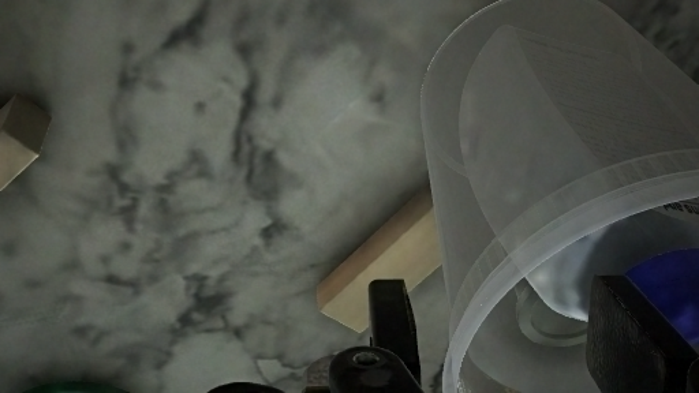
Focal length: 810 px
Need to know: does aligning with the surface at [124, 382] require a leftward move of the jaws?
Yes.

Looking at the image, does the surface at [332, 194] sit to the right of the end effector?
No.

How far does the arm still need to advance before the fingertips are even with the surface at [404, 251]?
16.1 cm.

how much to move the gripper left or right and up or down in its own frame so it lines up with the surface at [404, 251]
0.4 cm to the left, 4.9 cm down.

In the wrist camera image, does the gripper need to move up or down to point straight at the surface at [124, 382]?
Down.

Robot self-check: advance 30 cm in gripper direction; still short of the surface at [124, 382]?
No.

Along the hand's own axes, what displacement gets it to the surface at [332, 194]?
3.4 cm to the left, 2.6 cm down, 16.7 cm forward.

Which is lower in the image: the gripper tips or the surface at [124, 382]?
The surface at [124, 382].

